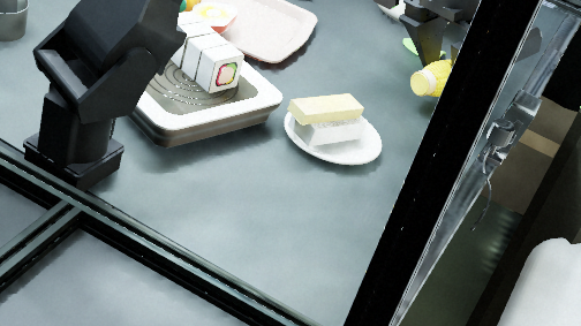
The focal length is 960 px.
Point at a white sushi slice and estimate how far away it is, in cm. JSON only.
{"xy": [201, 44], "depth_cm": 92.1}
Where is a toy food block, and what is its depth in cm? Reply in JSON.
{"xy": [336, 131], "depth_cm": 93.9}
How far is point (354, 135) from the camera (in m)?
0.961
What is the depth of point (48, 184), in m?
0.799
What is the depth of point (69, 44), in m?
0.787
